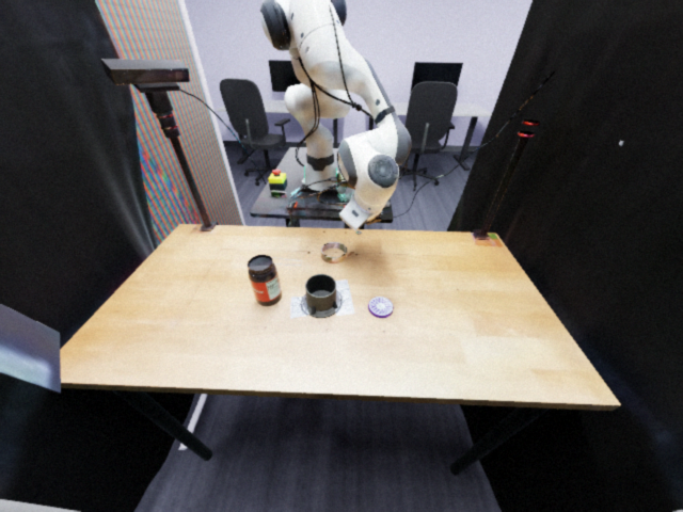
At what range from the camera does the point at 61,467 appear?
2.080ft

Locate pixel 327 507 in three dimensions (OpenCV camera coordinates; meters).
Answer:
(-0.057, 0.988, 1.007)

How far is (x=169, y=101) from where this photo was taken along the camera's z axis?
703mm

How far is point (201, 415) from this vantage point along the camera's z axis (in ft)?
4.100

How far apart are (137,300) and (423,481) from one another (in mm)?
1270

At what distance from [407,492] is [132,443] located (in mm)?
1028

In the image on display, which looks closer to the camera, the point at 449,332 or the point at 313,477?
the point at 449,332

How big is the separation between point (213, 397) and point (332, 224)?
5.641ft

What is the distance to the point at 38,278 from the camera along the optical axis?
1.826 ft

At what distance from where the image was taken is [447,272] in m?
0.791

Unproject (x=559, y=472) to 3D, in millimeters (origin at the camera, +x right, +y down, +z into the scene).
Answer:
(621, 614, 729)

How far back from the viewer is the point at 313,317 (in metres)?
0.658

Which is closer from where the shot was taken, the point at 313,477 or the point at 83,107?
the point at 83,107

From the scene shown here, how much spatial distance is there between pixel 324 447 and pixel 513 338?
0.986 m

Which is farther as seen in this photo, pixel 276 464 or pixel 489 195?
pixel 276 464

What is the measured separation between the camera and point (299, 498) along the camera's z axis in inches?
40.37

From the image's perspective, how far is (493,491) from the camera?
1.034 metres
